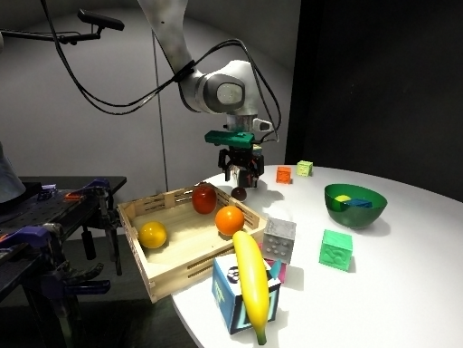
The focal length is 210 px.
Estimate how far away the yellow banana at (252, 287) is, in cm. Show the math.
Real size: about 3.5 cm
Endpoints: (241, 289), (268, 285)
Size in the image = sqrt((268 - 241)^2 + (289 - 285)^2) = 27 px
Distance from the camera = focal length * real size / size in the image = 210 * 3.5 / 27 = 27.2 cm
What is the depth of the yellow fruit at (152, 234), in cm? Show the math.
Real size: about 5.7 cm
Endpoints: (152, 221), (152, 248)
Size in the image = 248 - 221 = 27 px
Distance from the camera = focal length * real size / size in the image = 210 * 5.7 / 27 = 44.3 cm
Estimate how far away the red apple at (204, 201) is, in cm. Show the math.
Real size: about 8.2 cm
Endpoints: (204, 186), (204, 214)
Size in the image = 214 - 186 = 28 px
Distance from the camera = focal length * real size / size in the image = 210 * 8.2 / 28 = 61.5 cm
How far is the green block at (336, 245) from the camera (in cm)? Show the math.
Real size: about 7.4 cm
Endpoints: (332, 267), (340, 232)
Size in the image = sqrt((340 - 332)^2 + (267 - 232)^2) = 36 px
Distance from the camera = focal length * real size / size in the image = 210 * 7.4 / 36 = 43.2 cm
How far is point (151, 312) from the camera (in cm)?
111.1
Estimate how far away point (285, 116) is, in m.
1.68
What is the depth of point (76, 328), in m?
0.62
